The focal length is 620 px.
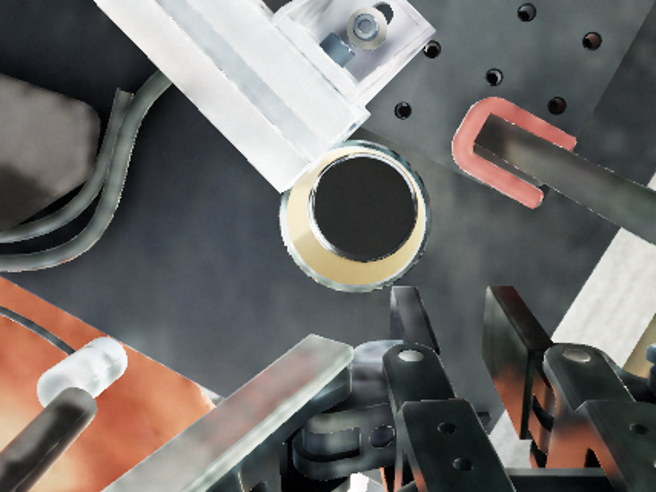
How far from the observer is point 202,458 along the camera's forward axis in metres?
0.09

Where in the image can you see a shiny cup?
(328, 219)

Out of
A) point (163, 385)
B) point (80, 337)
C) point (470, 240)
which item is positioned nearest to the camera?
point (470, 240)

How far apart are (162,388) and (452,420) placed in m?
0.61

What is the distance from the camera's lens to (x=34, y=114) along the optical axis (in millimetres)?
265

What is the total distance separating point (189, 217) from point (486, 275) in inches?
5.21

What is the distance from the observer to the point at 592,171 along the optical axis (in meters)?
0.21

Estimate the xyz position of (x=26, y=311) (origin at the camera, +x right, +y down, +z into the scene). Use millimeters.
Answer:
(-287, 62, 581)

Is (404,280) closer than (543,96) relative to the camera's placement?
No

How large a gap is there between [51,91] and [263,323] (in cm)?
13.9

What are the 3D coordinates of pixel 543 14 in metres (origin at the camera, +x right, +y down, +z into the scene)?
(0.078, -0.084, 0.226)

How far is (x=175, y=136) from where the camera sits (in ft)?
0.89

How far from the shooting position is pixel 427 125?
0.24 metres

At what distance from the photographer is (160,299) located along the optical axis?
0.29 metres

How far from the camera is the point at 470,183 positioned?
0.25 meters

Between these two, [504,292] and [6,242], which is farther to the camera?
[6,242]

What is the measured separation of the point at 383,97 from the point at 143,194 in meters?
0.12

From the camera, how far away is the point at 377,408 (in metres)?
0.12
